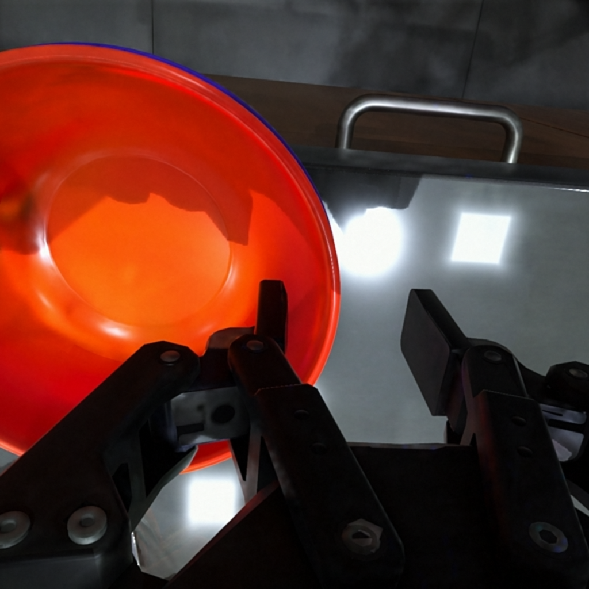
is the camera less than 240 cm away from the surface at (190, 15)
Yes.
Check which of the surface at (554, 175) and the surface at (537, 72) is farther from the camera. Tell me briefly.
The surface at (537, 72) is deeper.
Which of the surface at (257, 343) and the surface at (206, 155) is at the greater distance from the camera? Tell me briefly.
The surface at (206, 155) is further away.
Check whether the distance from the camera to the surface at (14, 532) is below 3 cm.
No.
How far into the scene is the surface at (544, 493), counting from the camera? Roughly is fine. Tell me briefly.
Looks like 8 cm.
What's the as-the-crow-flies distance from the surface at (544, 493) to the surface at (257, 343)? Roughly is fine. Tell me briefly.
That's roughly 6 cm.
